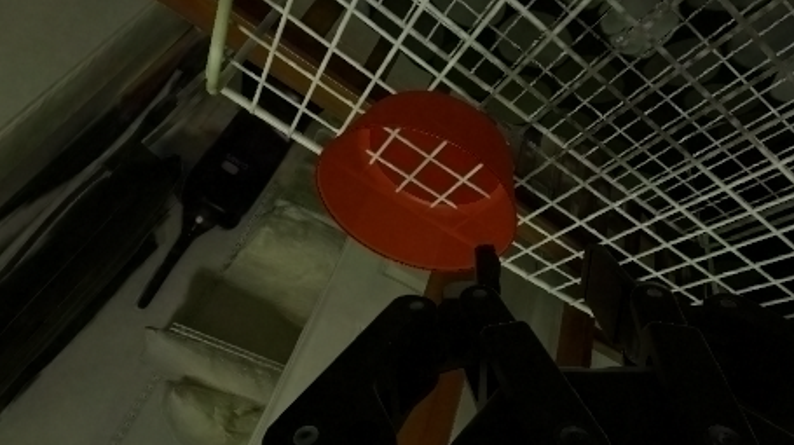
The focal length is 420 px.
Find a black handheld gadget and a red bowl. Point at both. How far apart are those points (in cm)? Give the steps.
Black handheld gadget: at (224, 189), depth ≈ 169.4 cm
Red bowl: at (379, 220), depth ≈ 29.1 cm
Difference across the image ≈ 89.5 cm
Depth difference = 169.4 - 29.1 = 140.3 cm
Straight-line distance = √(difference across the image² + depth difference²) = √(89.5² + 140.3²) = 166.4 cm
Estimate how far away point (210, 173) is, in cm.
168.1
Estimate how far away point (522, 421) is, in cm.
7.6
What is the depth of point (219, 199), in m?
1.68
